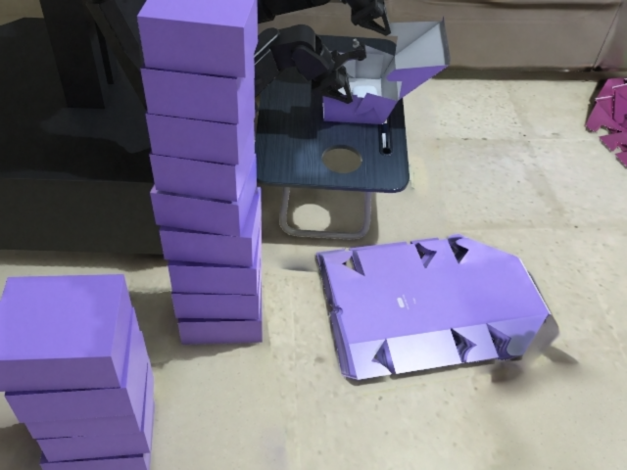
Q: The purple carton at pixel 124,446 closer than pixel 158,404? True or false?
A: true
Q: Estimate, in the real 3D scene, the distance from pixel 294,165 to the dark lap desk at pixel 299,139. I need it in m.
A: 0.08 m
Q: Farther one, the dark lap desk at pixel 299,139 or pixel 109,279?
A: the dark lap desk at pixel 299,139
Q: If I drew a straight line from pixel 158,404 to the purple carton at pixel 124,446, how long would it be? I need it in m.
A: 0.17 m
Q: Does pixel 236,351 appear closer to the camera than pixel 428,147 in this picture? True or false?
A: true
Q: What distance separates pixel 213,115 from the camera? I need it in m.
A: 0.94 m
